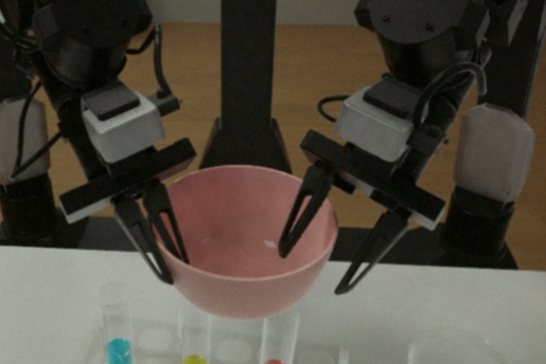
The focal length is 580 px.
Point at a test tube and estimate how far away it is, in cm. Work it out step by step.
Pixel: (116, 325)
Opposite edges: (112, 281), (115, 346)
Size in the image = sqrt((115 - 112)^2 + (346 - 281)^2) = 65 px
Physical size: about 5.9 cm
Distance = focal length * physical size / size in the image = 580 * 5.9 / 65 = 52.6 cm
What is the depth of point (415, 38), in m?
0.353
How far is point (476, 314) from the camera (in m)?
0.655
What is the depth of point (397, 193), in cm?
39.8
